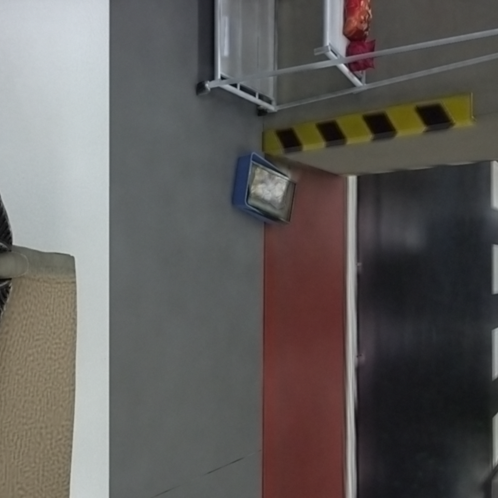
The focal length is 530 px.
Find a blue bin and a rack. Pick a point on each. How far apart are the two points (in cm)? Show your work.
Blue bin: at (267, 185), depth ≈ 205.5 cm
Rack: at (252, 39), depth ≈ 200.1 cm
Gap across the image ≈ 55.3 cm
Depth gap = 205.5 - 200.1 = 5.4 cm
Total distance = sqrt(gap across the image^2 + depth gap^2) = sqrt(55.3^2 + 5.4^2) = 55.6 cm
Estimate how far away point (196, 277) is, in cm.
185.3
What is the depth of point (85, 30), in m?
0.496
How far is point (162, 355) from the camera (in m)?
1.714
